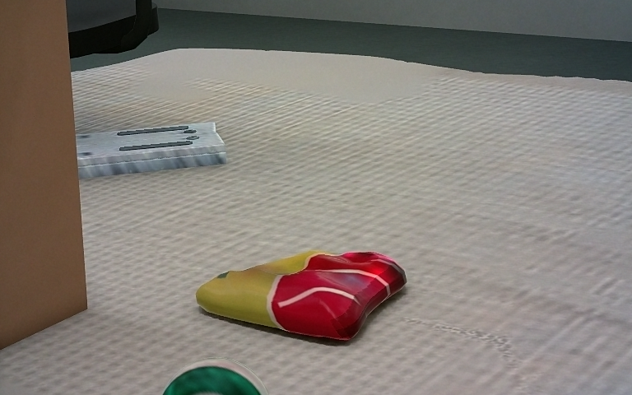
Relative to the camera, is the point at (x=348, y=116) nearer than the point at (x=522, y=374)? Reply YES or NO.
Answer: NO
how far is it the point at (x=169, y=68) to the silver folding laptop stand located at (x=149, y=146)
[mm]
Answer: 300 mm
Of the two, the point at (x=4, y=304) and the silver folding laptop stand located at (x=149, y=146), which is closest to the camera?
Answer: the point at (x=4, y=304)
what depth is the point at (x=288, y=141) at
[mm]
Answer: 847 mm
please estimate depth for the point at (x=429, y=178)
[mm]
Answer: 752 mm
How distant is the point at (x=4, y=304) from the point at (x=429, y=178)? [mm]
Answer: 290 mm
